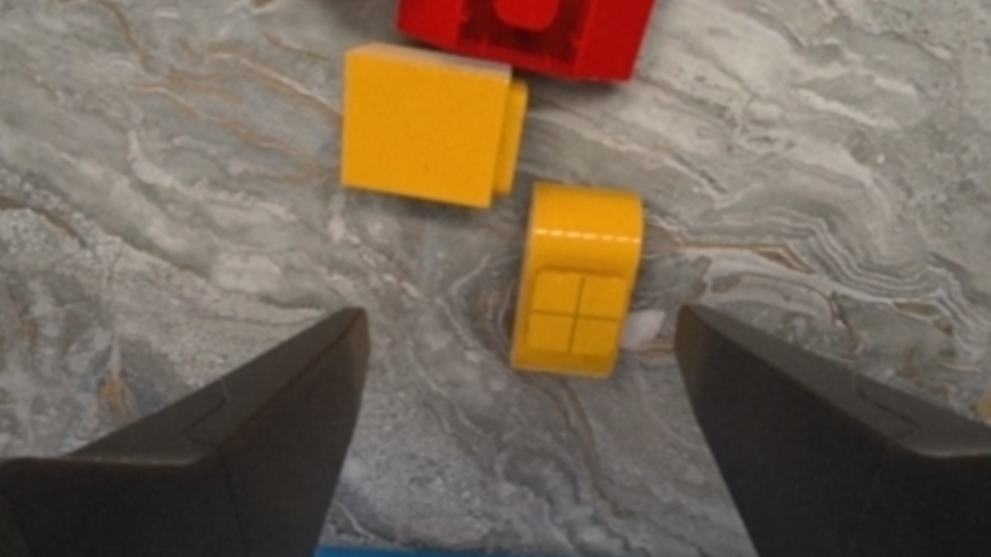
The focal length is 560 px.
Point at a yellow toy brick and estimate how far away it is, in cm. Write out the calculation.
Location: (403, 116)
Edge pixels: (343, 111), (519, 139)
Span in the image = √((519 − 343)² + (139 − 111)²) = 178 px
Actual span ≈ 4.3 cm
Depth = focal length × actual span / span in the image = 560 × 4.3 / 178 = 13.5 cm
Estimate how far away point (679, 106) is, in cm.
16.2
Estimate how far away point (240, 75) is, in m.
0.163
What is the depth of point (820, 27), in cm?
15.1
